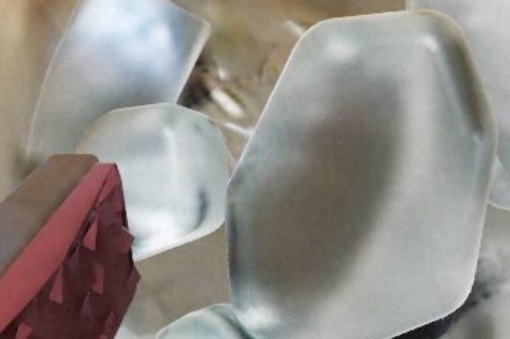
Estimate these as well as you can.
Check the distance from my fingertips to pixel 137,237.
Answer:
0.034 metres.
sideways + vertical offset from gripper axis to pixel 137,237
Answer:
0.028 metres left, 0.011 metres down.
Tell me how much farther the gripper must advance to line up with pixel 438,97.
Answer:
0.007 metres.
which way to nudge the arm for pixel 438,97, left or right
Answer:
Right.
